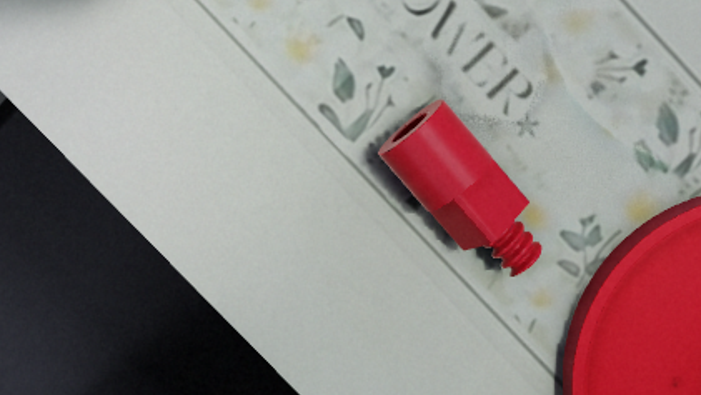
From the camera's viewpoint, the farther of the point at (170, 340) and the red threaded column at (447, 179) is the point at (170, 340).
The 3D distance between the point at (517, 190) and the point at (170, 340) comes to 20.9 in.
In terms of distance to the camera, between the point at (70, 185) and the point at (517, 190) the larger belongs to the point at (70, 185).
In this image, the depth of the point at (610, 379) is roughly 26.8 in.
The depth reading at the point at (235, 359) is 43.5 in.
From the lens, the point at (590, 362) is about 26.7 in away.
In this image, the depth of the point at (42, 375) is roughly 43.2 in.
